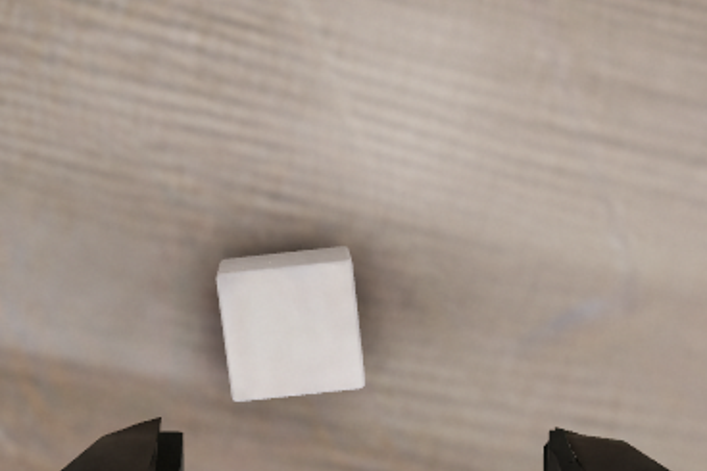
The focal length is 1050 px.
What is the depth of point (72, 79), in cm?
23.6
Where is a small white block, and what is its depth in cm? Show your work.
Pixel: (269, 314)
Edge pixels: (282, 253), (298, 395)
Apparent span = sqrt((298 - 282)**2 + (395 - 253)**2) = 143 px
Physical span ~ 3.2 cm
Depth = focal length * physical span / apparent span = 1050 * 3.2 / 143 = 23.5 cm
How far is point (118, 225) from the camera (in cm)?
24.2
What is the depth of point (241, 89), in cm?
23.7
